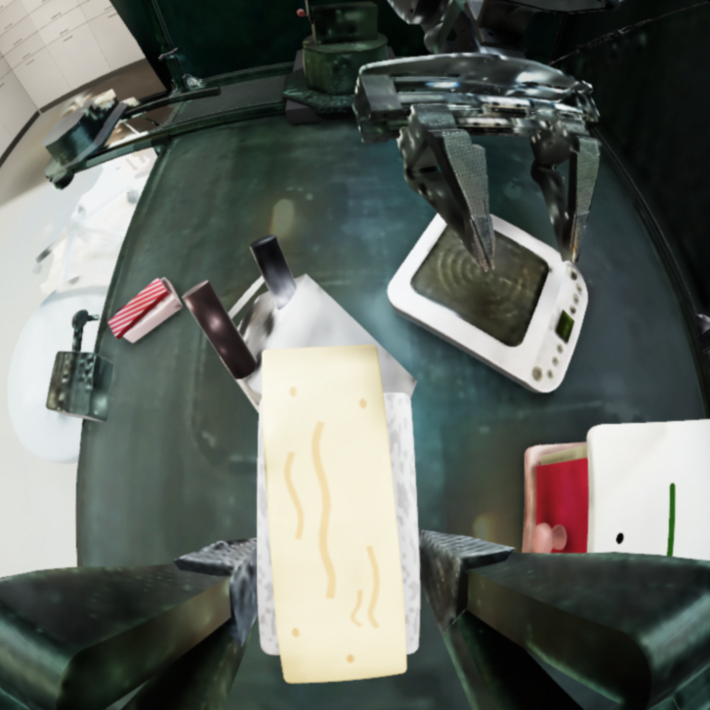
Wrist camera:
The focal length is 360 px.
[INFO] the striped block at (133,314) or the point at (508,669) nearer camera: the point at (508,669)
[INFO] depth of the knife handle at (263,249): 0.179 m
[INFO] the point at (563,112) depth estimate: 0.147 m
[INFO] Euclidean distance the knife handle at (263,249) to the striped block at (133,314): 0.221 m
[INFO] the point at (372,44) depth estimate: 0.369 m
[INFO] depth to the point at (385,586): 0.060 m
